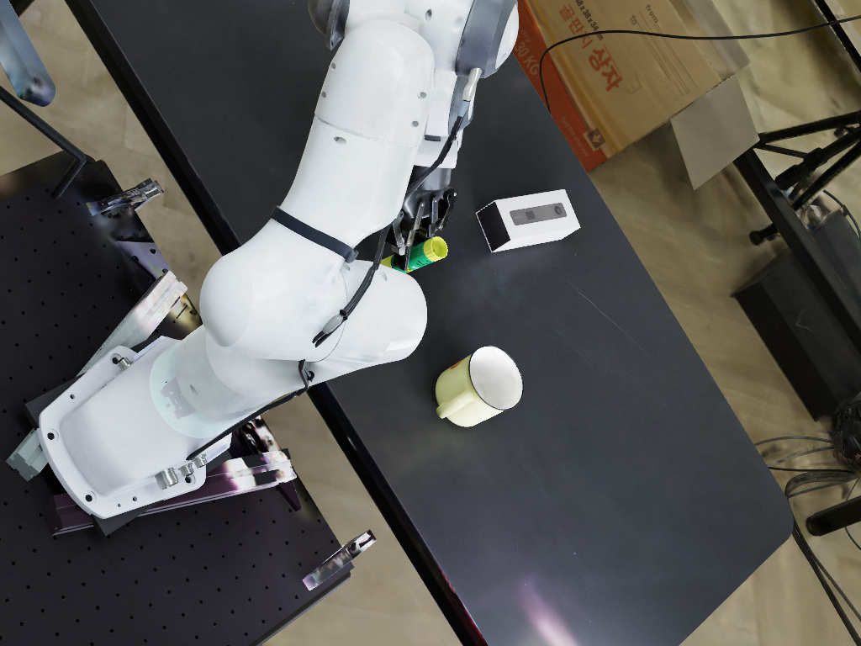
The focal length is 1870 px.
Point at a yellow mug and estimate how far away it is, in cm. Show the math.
Position in the image: (467, 389)
Opposite edges: (437, 402), (518, 368)
Apparent size = sqrt((518 - 437)^2 + (402 - 368)^2) = 88 px
Physical size ≈ 12.1 cm
Depth = focal length * physical size / apparent size = 1870 * 12.1 / 88 = 257.1 cm
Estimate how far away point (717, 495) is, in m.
2.84
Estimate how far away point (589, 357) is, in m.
2.78
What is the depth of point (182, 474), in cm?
210.7
